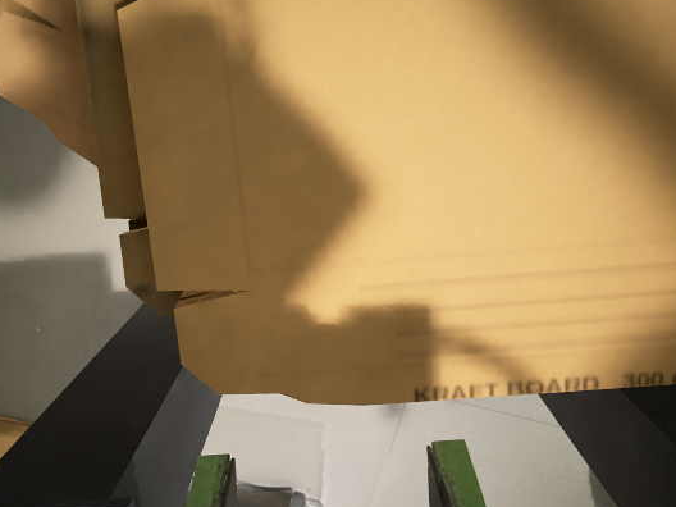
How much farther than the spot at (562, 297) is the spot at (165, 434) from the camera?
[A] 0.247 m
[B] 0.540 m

B

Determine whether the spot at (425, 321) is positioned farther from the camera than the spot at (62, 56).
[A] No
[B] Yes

A

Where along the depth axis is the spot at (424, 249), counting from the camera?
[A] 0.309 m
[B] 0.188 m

B

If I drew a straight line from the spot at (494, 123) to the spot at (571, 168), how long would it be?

0.025 m

